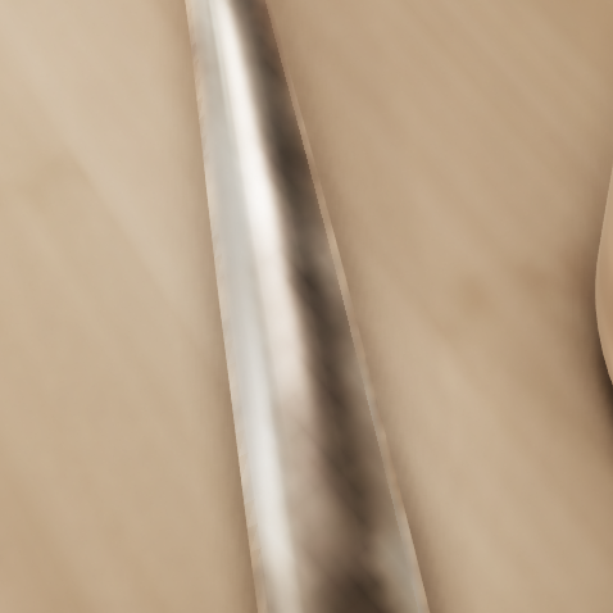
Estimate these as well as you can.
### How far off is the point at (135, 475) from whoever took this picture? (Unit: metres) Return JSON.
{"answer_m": 0.083}

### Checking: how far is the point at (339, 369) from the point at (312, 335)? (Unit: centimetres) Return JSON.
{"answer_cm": 0.3}

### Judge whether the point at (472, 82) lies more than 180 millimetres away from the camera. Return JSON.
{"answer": false}

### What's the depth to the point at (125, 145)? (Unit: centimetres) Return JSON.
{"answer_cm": 9.7}

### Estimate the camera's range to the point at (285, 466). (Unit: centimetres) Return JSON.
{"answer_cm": 7.2}

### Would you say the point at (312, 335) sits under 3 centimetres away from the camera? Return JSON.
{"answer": false}

